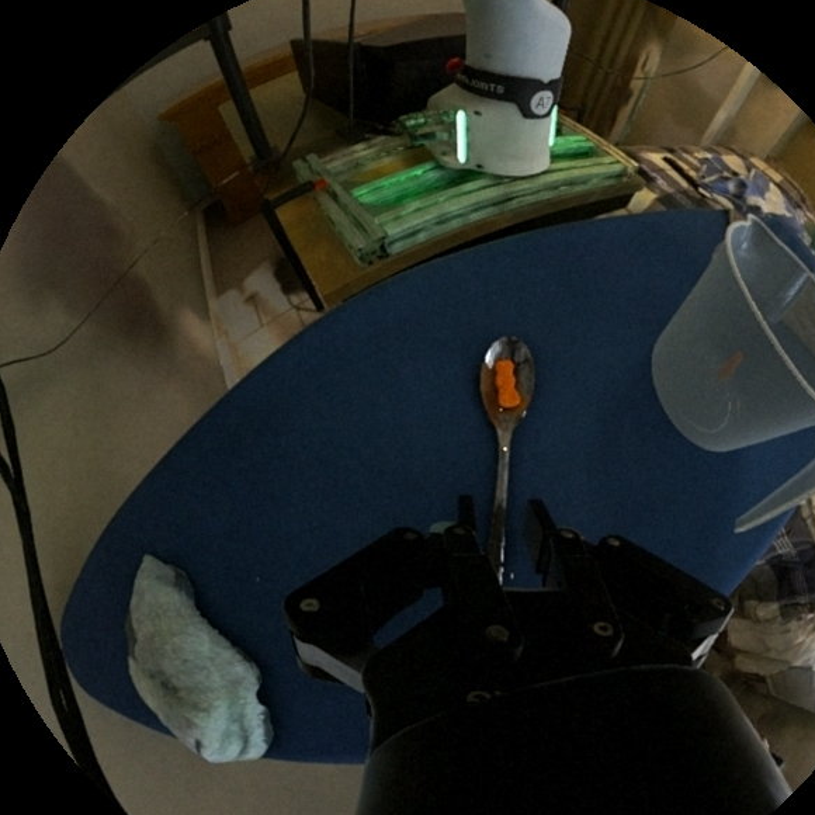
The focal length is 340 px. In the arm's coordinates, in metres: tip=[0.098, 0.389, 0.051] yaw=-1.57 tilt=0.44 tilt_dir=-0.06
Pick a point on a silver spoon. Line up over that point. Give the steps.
Silver spoon: pixel (516, 353)
Spot straight below the gripper: (494, 514)
Offset right in the picture: about 0.010 m
Offset up in the picture: about 0.098 m
Picture right, in the arm's axes = (cos(yaw), sin(yaw)) = (cos(-1.57), sin(-1.57)) = (0.001, -1.000)
Picture up, in the arm's axes = (-sin(yaw), cos(yaw)) = (1.000, 0.001)
Move = offset right * picture right + offset up * picture up = 0.010 * (0.001, -1.000) + 0.098 * (1.000, 0.001) = (0.098, -0.010) m
New position = tip + move = (0.098, 0.389) + (0.098, -0.010) = (0.196, 0.379) m
Length of the move = sqrt(0.098^2 + (-0.010)^2) = 0.099 m
Lined up to begin with (within 0.02 m)? 0.099 >= 0.02, so no
